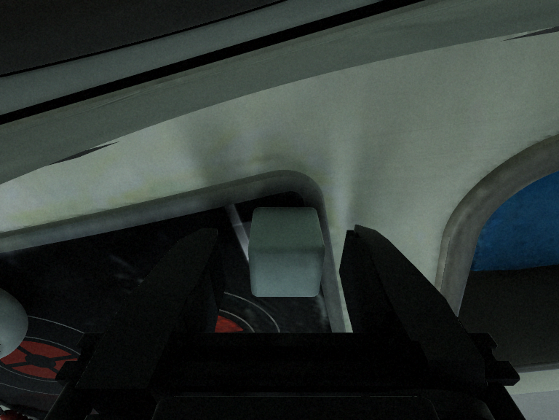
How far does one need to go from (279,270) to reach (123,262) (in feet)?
0.255

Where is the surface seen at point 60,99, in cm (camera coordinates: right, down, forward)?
(-7.0, -3.5, 8.1)

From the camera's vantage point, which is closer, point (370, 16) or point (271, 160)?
point (370, 16)

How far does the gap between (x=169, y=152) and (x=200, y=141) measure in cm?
1.2

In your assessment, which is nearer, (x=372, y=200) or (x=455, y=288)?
(x=372, y=200)

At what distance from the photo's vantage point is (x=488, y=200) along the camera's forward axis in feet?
0.319

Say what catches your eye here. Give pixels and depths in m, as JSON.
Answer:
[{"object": "cube", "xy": [296, 258], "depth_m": 0.080}]

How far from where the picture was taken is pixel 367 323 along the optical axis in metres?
0.068

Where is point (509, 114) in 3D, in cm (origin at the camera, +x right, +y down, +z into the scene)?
(7.6, -3.2, 8.3)

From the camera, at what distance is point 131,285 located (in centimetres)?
12.3

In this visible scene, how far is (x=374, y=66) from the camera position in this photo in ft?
0.247

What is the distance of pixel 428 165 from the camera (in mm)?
93

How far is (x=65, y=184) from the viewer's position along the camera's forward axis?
0.097 meters

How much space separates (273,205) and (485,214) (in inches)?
3.34

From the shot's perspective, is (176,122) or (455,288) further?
(455,288)

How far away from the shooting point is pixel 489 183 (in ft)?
0.310

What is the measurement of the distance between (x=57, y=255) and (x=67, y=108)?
68 mm

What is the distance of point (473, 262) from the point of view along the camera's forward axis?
0.671ft
